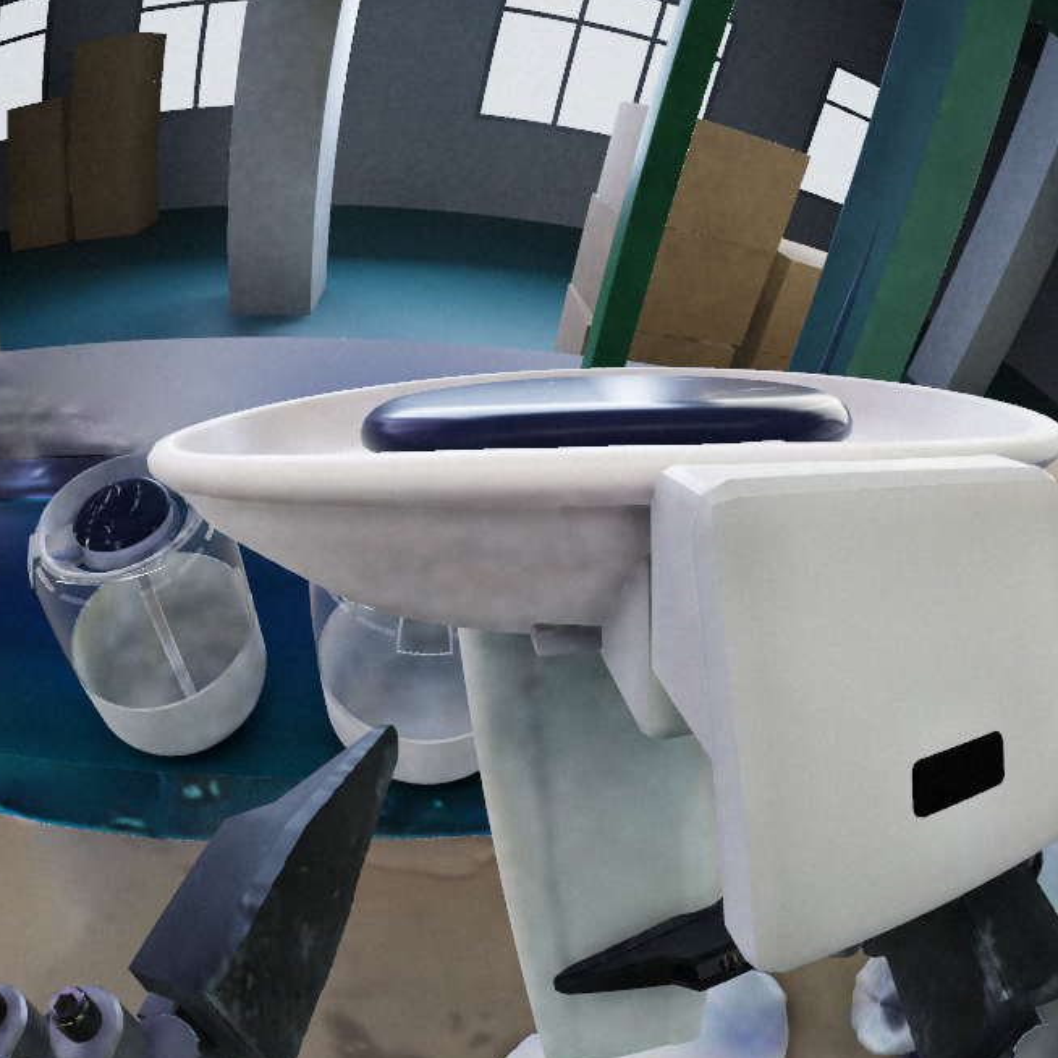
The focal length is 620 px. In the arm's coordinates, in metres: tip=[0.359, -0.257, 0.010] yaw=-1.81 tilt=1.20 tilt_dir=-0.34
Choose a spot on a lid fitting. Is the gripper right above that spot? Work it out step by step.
Lid fitting: at (120, 500)
Spot straight below the gripper: (593, 771)
Error right in the picture ≈ -0.301 m
Error up in the picture ≈ 0.209 m
Picture right, in the arm's axes = (cos(yaw), sin(yaw)) = (cos(-1.81), sin(-1.81)) = (-0.237, -0.972)
Picture up, in the arm's axes = (-sin(yaw), cos(yaw)) = (0.972, -0.237)
Move = error right × picture right + error up × picture up = -0.301 × (-0.237, -0.972) + 0.209 × (0.972, -0.237) = (0.274, 0.243) m
Target = tip + move = (0.359, -0.257) + (0.274, 0.243) = (0.633, -0.014) m
Length of the move = √(0.274² + 0.243²) = 0.366 m
Lined up (within 0.02 m)? 0.366 ≥ 0.02, so no
